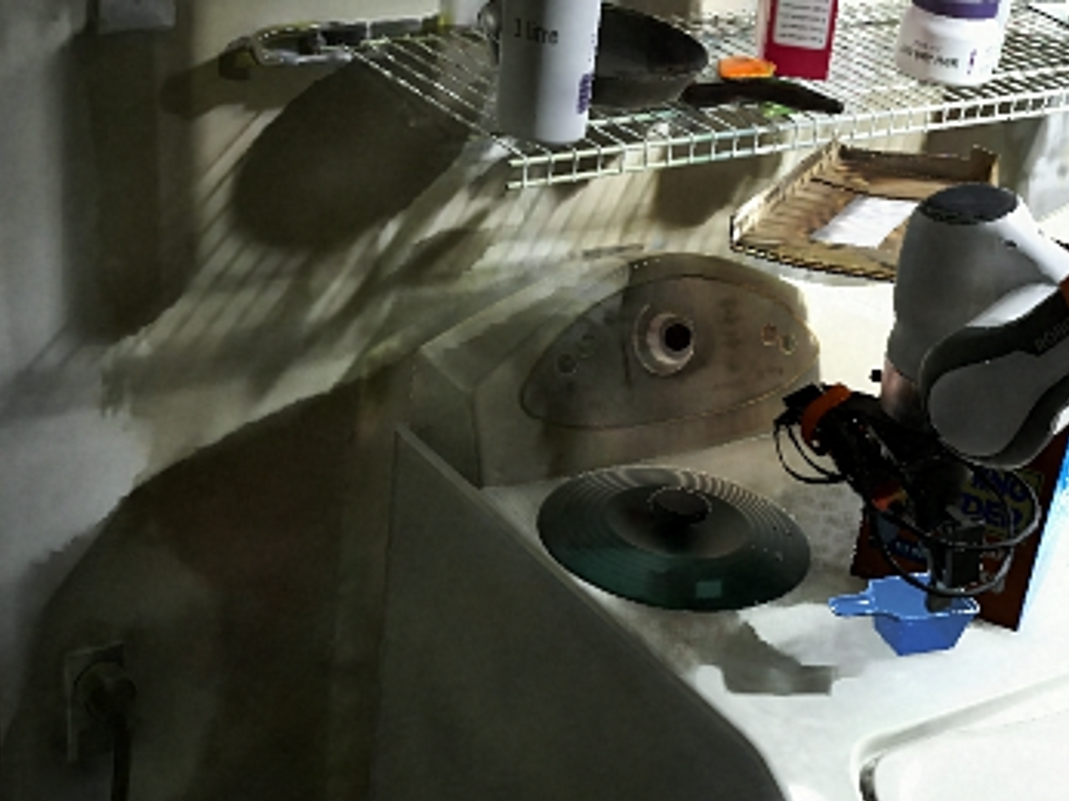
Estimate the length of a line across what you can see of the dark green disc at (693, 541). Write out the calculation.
Actual size ≈ 24.2 cm
Opposite edges: (539, 511), (809, 565)
Size in pixels = sqrt((809 - 539)^2 + (565 - 511)^2) = 275 px
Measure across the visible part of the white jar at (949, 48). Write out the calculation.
Actual size ≈ 10.1 cm
Opposite edges: (897, 38), (994, 57)
Size in pixels = sqrt((994 - 897)^2 + (57 - 38)^2) = 99 px
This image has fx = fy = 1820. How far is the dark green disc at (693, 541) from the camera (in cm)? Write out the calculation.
Distance = focal length * actual size / size in pixels = 1820 * 24.2 / 275 = 160.2 cm
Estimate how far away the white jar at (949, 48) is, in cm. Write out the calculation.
Distance = focal length * actual size / size in pixels = 1820 * 10.1 / 99 = 185.7 cm
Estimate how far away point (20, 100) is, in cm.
153.9
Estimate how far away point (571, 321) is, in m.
1.67
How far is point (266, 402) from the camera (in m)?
1.85
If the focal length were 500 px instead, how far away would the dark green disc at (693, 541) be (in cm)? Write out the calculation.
Distance = focal length * actual size / size in pixels = 500 * 24.2 / 275 = 44.0 cm
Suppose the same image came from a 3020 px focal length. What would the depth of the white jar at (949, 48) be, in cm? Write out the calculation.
Distance = focal length * actual size / size in pixels = 3020 * 10.1 / 99 = 308.1 cm
